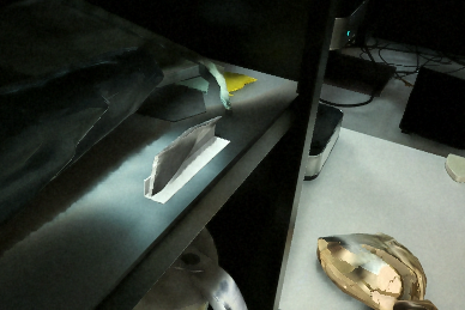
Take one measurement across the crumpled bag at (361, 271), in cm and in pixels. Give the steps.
True size ≈ 11.9 cm
Edges: (325, 271), (423, 271)
Apparent size = 423 - 325 = 98 px
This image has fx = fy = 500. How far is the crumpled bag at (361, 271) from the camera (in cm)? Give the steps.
Depth = focal length · true size / apparent size = 500 · 11.9 / 98 = 60.7 cm
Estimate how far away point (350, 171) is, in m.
0.838
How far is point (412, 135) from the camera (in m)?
1.232
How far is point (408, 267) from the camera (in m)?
0.578
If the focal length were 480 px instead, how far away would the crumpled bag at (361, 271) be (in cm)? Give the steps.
Depth = focal length · true size / apparent size = 480 · 11.9 / 98 = 58.3 cm
